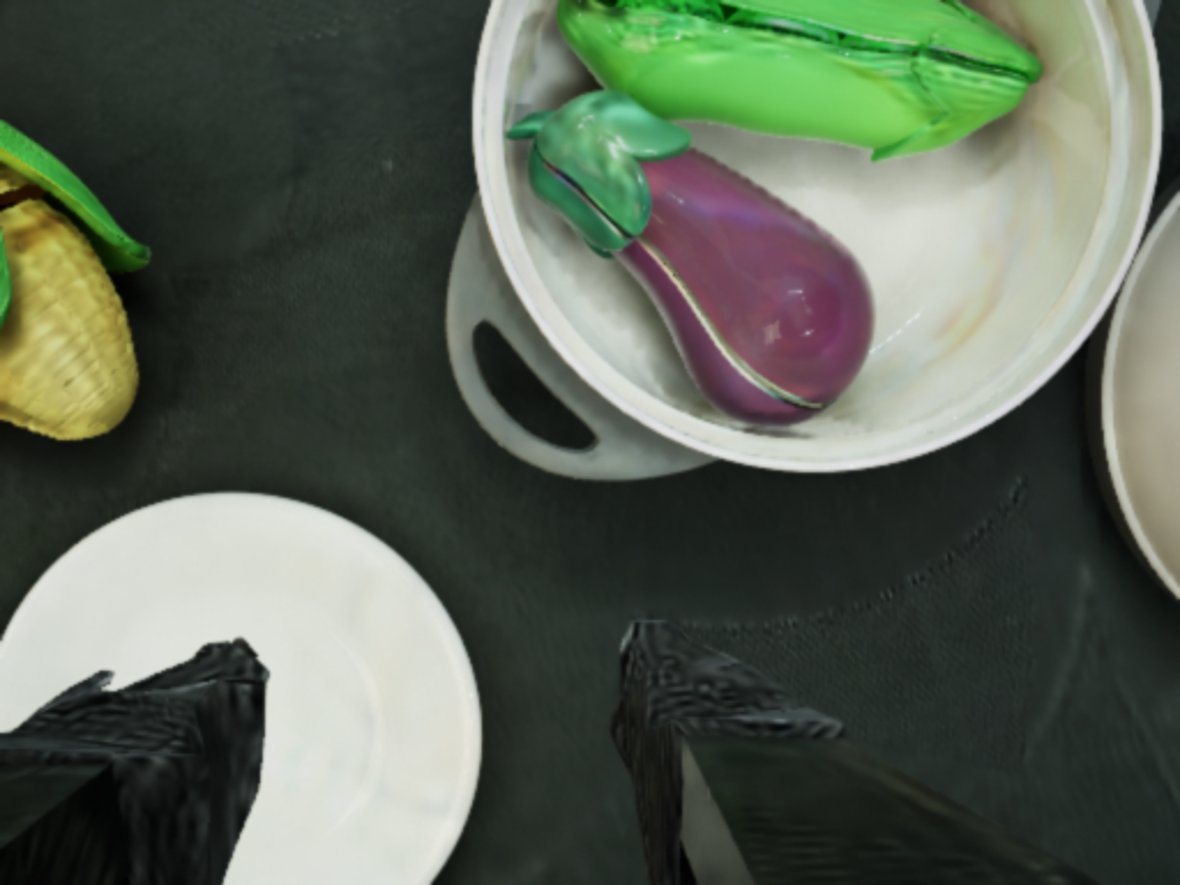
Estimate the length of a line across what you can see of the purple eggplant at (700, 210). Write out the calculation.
True span ≈ 7.3 cm
Endpoints: (584, 94), (860, 370)
Apparent span = √((860 - 584)² + (370 - 94)²) = 390 px
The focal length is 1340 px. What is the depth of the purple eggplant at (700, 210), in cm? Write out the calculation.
Depth = focal length · true span / apparent span = 1340 · 7.3 / 390 = 25.1 cm
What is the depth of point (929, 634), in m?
0.290
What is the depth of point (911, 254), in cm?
28.1
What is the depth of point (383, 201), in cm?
27.7
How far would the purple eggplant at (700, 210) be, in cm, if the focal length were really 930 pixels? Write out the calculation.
Depth = focal length · true span / apparent span = 930 · 7.3 / 390 = 17.4 cm
